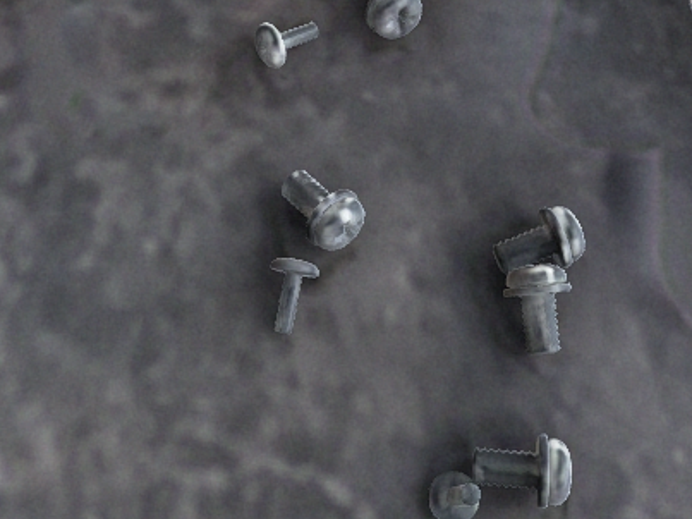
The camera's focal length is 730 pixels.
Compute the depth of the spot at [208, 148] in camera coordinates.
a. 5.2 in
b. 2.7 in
a. 5.2 in
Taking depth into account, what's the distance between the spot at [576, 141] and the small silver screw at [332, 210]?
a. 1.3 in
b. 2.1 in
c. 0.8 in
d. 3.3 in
b. 2.1 in
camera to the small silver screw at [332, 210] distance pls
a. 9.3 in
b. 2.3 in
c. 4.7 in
c. 4.7 in
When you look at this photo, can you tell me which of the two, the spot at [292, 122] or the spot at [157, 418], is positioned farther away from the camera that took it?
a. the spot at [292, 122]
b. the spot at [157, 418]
a. the spot at [292, 122]
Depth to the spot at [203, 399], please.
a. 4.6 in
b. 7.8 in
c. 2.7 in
a. 4.6 in
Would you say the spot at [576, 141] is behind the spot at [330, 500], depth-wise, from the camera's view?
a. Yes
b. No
a. Yes
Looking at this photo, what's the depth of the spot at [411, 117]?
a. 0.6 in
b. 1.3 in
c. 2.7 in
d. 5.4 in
d. 5.4 in
